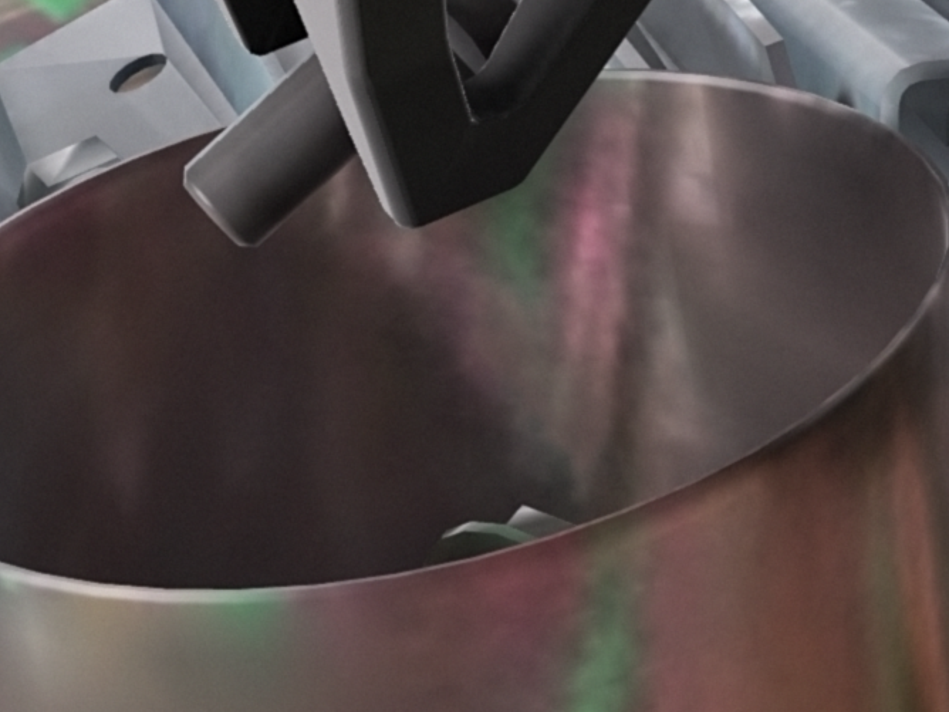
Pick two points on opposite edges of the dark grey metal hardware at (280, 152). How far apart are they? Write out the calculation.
Actual size ≈ 1.0 cm
Opposite edges: (243, 112), (316, 192)
Size in the image = √((316 − 243)² + (192 − 112)²) = 108 px
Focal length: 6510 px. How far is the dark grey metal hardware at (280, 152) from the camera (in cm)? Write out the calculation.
Distance from the camera = focal length × actual size ÷ size in the image = 6510 × 1.0 ÷ 108 = 60.3 cm
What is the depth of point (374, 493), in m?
0.70
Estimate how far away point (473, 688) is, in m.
0.59
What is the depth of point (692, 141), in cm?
67.4
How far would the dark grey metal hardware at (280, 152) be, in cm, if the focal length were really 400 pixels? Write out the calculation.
Distance from the camera = focal length × actual size ÷ size in the image = 400 × 1.0 ÷ 108 = 3.7 cm
